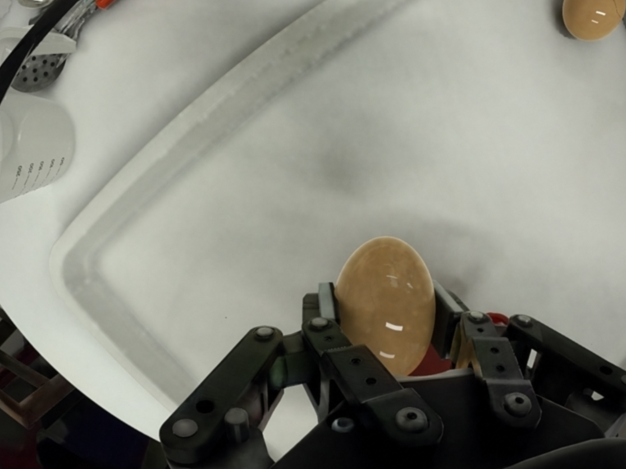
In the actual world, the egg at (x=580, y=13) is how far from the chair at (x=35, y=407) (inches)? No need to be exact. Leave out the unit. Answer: 35
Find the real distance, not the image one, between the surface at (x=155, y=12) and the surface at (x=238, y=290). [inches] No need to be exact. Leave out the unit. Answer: 8
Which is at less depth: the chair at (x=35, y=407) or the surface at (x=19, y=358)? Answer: chair at (x=35, y=407)
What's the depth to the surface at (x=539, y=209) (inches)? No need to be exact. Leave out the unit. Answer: 9
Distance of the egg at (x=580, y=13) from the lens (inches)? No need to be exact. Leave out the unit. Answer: 7
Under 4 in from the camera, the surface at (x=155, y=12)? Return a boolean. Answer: false
